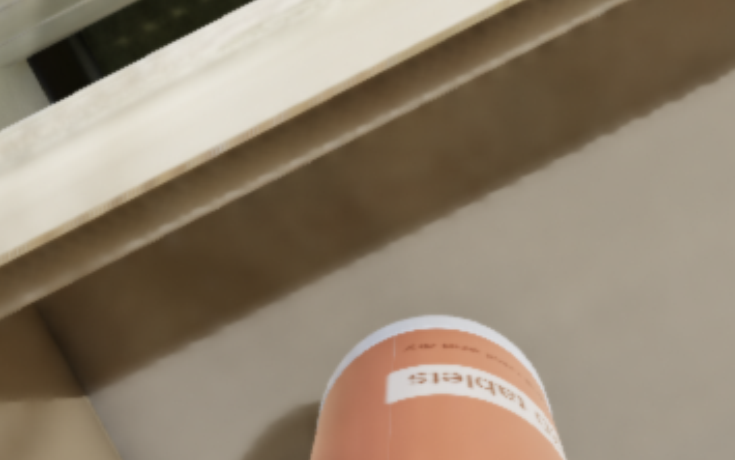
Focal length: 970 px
* **lens-to-spot at pixel (135, 228) distance:** 17.7 cm.
* **camera range to the spot at pixel (371, 61):** 14.8 cm.
* **estimated depth of the spot at pixel (613, 257):** 26.2 cm.
* **the spot at pixel (547, 189) vs the spot at pixel (141, 119) farther:** The spot at pixel (547, 189).
* **depth at the spot at pixel (651, 390):** 26.8 cm.
* **the spot at pixel (417, 135) depth:** 26.1 cm.
* **the spot at pixel (141, 119) to the spot at pixel (417, 135) straight line:** 11.9 cm.
